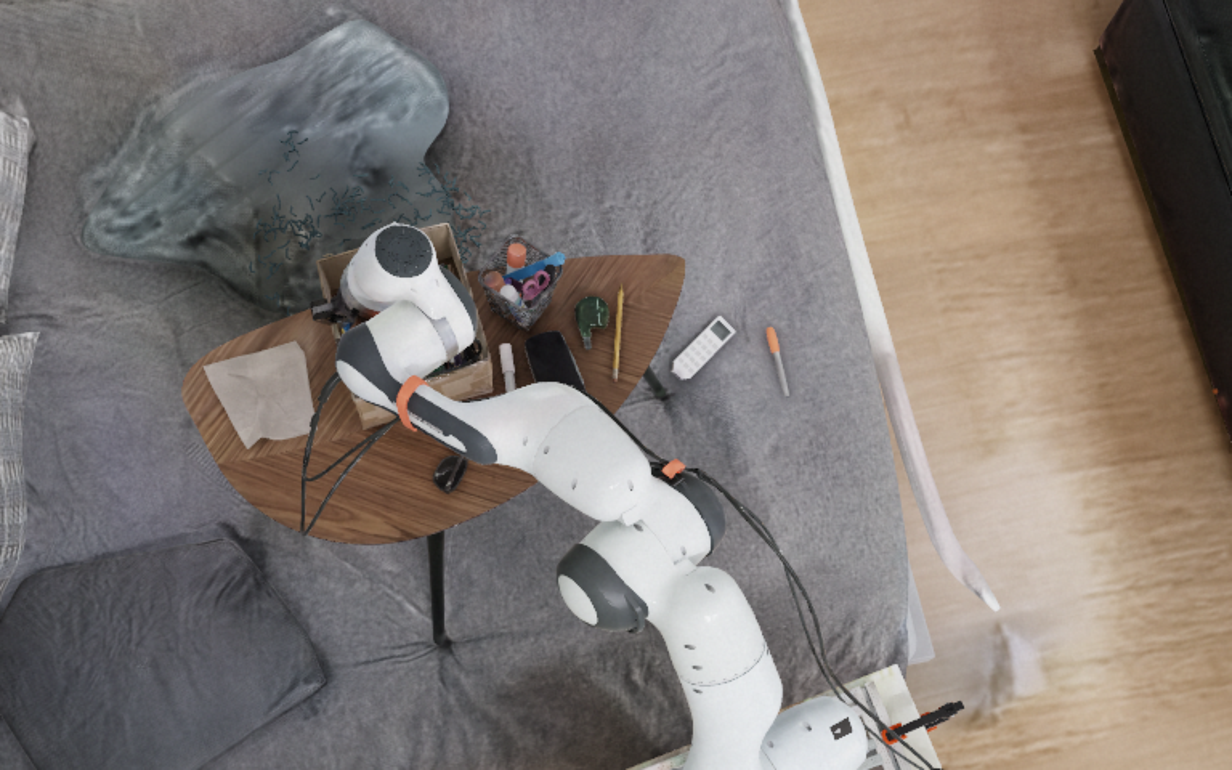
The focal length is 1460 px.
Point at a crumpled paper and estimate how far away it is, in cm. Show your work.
Position in the image: (255, 400)
Edges: (224, 408), (309, 385)
Size in pixels = √((309 − 224)² + (408 − 385)²) = 88 px
Actual size ≈ 12.5 cm
Depth = focal length × actual size ÷ size in pixels = 1460 × 12.5 ÷ 88 = 207.4 cm
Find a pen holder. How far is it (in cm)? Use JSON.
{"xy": [536, 308], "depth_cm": 210.6}
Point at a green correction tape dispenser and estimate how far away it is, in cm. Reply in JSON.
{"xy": [586, 308], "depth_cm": 217.7}
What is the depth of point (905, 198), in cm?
330.2
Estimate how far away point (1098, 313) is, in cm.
322.9
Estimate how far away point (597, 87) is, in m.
2.839
